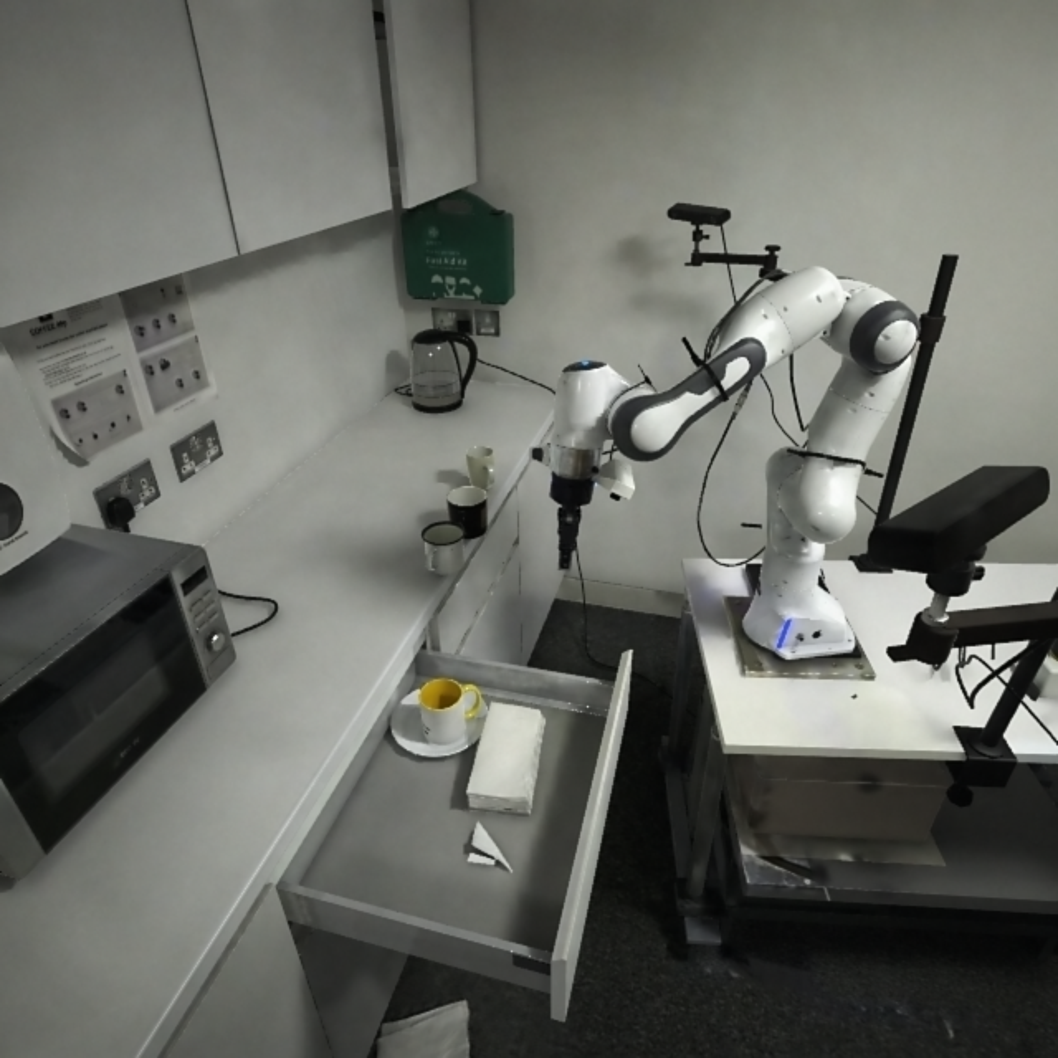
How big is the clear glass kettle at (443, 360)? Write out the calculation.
Actual size ≈ 22.6 cm
Opposite edges: (443, 330), (443, 405)
Size in the image = 405 − 330 = 75 px
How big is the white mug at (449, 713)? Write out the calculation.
Actual size ≈ 11.7 cm
Opposite edges: (449, 679), (449, 743)
Size in the image = 743 − 679 = 64 px
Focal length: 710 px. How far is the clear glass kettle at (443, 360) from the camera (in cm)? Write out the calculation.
Distance from the camera = focal length × actual size ÷ size in the image = 710 × 22.6 ÷ 75 = 213.9 cm
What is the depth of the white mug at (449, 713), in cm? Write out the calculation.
Distance from the camera = focal length × actual size ÷ size in the image = 710 × 11.7 ÷ 64 = 129.8 cm
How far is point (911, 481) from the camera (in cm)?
226.3
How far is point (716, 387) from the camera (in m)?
1.049
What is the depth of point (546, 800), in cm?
123.1
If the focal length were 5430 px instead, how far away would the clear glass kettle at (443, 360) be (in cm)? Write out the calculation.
Distance from the camera = focal length × actual size ÷ size in the image = 5430 × 22.6 ÷ 75 = 1636.2 cm
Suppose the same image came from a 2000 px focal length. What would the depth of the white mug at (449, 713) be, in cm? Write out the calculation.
Distance from the camera = focal length × actual size ÷ size in the image = 2000 × 11.7 ÷ 64 = 365.6 cm
